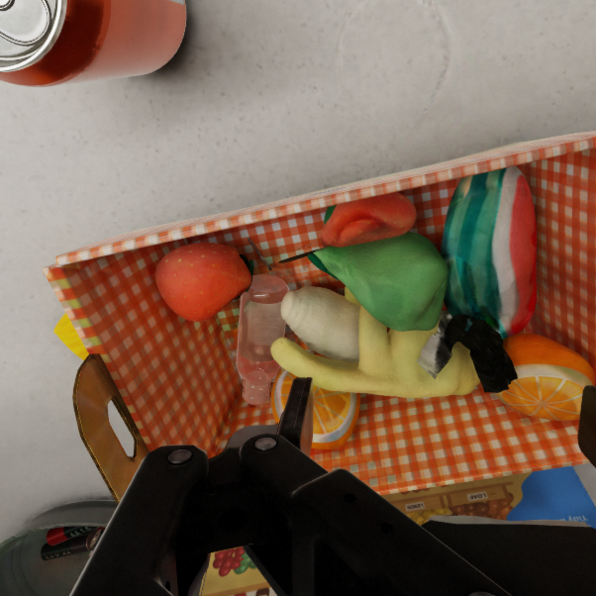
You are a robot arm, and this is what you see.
In the wrist camera view, aligning the jaws with the plush watermelon slice at <492, 249> takes a move of 1.6 in right and 1.5 in up.
From the hand's current position, the plush orange at <544, 368> is to the right.
To bring the jaws onto the plush strawberry at <225, 275> vertically in the wrist view, the gripper should travel 0.8 in up.
Ignoring sideways offset, the plush watermelon slice at <492, 249> is ahead of the fingertips along the gripper's axis by 3.2 in.
In the pointing direction, the distance still to close between the jaws and the plush strawberry at <225, 275> is 3.6 in.
The move that takes the tool tip to the green toy at <398, 280>, in its own frame, is 0.2 in left, 0.9 in up and 3.2 in forward.
From the wrist cam's viewpoint, getting the tool on point <500, 147> means going up.
In this camera frame, the fingers aim at point <181, 48> once they move up.
